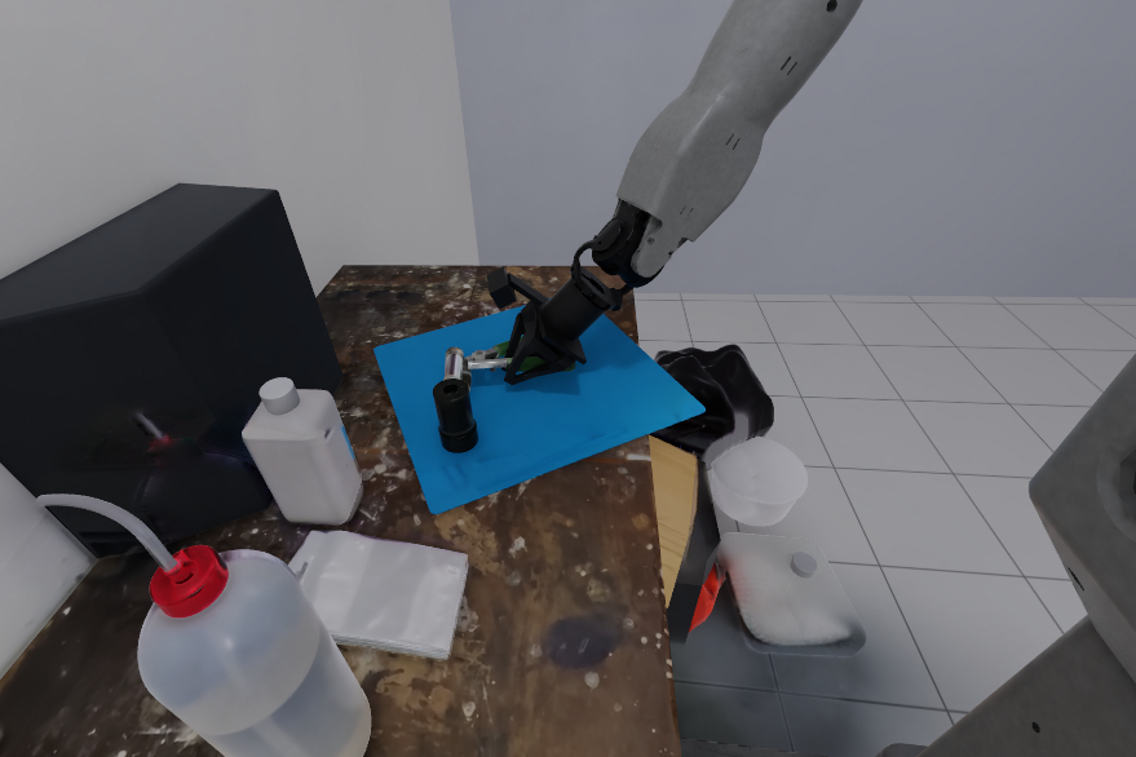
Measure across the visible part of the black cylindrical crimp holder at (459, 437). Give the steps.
Real span ≈ 9.0 cm
Edge pixels: (449, 378), (461, 453)
Span in the image = √((461 − 449)² + (453 − 378)²) = 76 px
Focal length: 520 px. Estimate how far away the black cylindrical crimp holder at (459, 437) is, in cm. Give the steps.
Depth = focal length × real span ÷ span in the image = 520 × 9.0 ÷ 76 = 61.6 cm
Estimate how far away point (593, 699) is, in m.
0.394
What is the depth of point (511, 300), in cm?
57.8
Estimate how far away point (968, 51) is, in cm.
160.9
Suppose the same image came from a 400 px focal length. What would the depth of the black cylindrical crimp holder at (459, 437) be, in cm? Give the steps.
Depth = focal length × real span ÷ span in the image = 400 × 9.0 ÷ 76 = 47.4 cm
